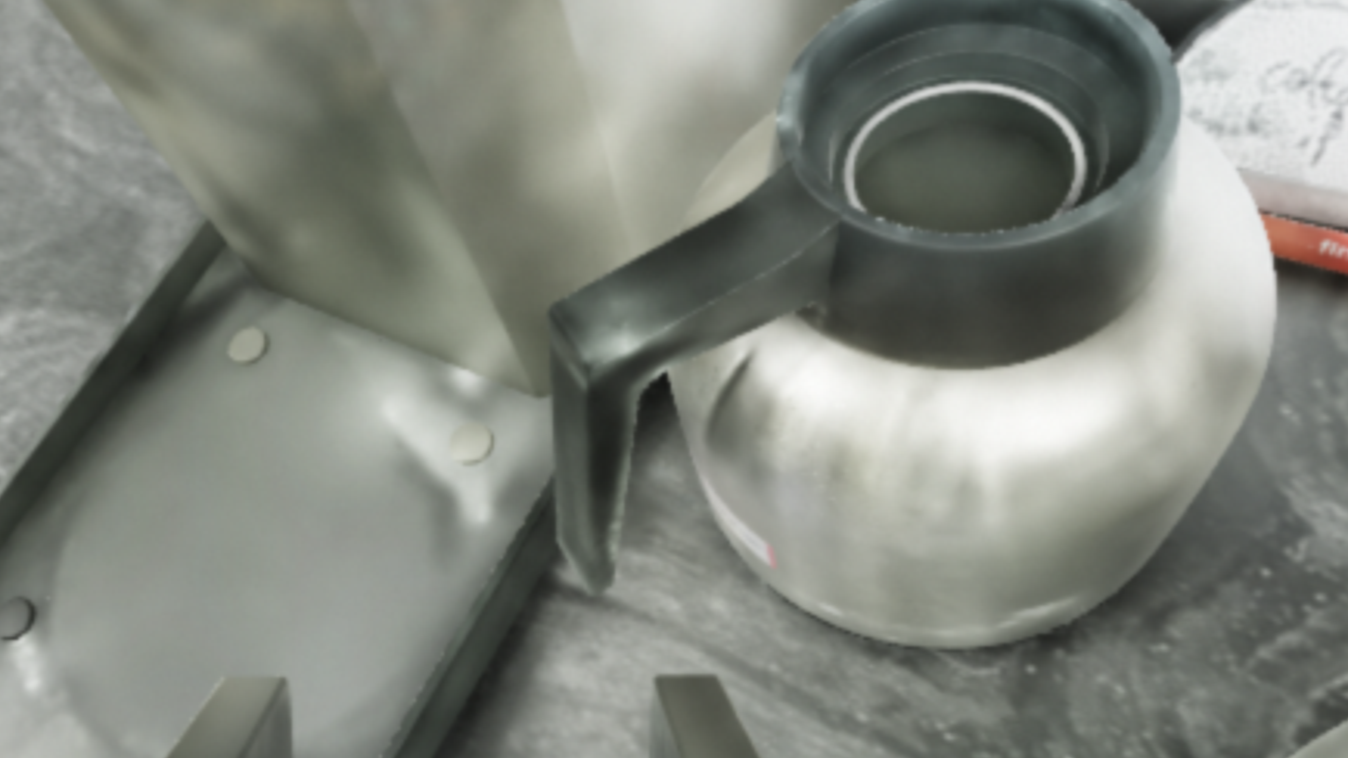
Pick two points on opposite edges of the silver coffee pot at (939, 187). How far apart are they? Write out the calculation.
Physical size: about 17.6 cm
Edges: (575, 292), (1276, 292)
Size in pixels = 1276 - 575 = 701 px
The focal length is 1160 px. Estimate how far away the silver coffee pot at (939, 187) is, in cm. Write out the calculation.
Depth = focal length * physical size / size in pixels = 1160 * 17.6 / 701 = 29.1 cm
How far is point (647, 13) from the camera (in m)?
0.331
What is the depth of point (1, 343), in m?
0.551
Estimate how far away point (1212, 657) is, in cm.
35.5
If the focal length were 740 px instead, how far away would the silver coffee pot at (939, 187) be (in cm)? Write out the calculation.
Depth = focal length * physical size / size in pixels = 740 * 17.6 / 701 = 18.6 cm
